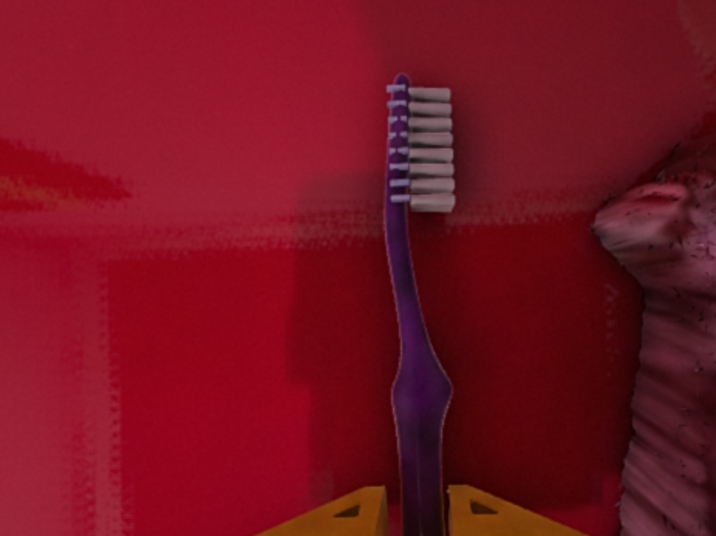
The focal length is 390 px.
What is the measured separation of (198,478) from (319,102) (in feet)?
0.353

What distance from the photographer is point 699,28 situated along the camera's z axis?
0.093m

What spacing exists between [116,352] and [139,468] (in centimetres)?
3.2

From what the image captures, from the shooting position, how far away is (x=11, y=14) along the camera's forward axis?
129 mm

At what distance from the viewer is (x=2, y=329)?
0.121 m

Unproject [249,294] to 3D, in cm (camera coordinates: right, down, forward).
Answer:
(-2.9, 0.7, 10.9)

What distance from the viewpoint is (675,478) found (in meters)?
0.073

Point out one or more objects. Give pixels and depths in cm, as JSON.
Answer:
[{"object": "purple toothbrush", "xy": [427, 145], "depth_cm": 8.7}]

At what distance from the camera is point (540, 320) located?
3.75 inches

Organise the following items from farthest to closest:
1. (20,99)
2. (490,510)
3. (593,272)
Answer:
1. (20,99)
2. (593,272)
3. (490,510)

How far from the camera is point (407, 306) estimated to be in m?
0.083

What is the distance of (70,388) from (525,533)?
12.1cm

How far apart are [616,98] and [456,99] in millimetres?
42

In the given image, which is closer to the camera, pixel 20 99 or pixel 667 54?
pixel 667 54

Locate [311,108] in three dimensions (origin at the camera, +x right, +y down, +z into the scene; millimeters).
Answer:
(-12, -44, 110)

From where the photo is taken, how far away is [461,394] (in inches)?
3.84

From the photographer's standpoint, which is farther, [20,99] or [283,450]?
[20,99]

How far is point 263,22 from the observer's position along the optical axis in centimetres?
11.5
